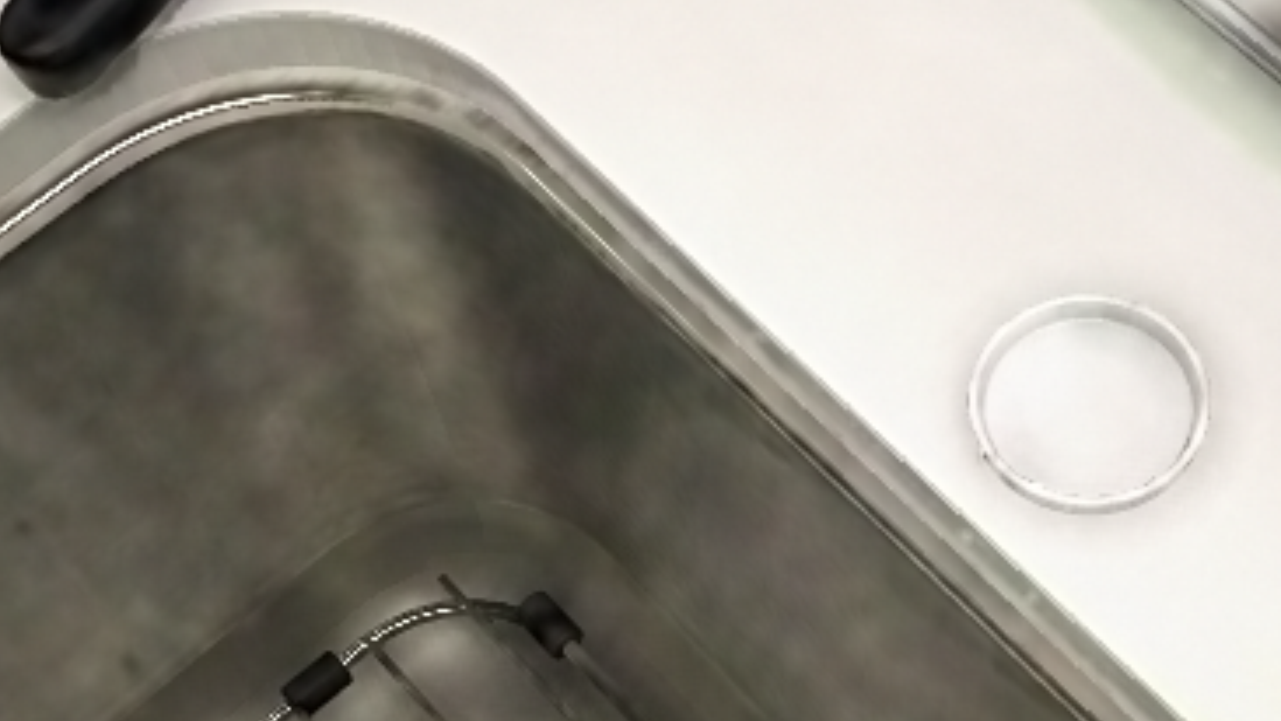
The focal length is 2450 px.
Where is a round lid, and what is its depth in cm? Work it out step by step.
Pixel: (1072, 421)
Edges: (966, 404), (1211, 404)
Size in the image = 1211 - 966 = 245 px
True size ~ 4.4 cm
Depth = focal length * true size / size in the image = 2450 * 4.4 / 245 = 44.0 cm
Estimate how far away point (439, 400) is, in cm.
63.8
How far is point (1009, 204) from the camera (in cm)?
47.4
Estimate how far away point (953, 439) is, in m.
0.452
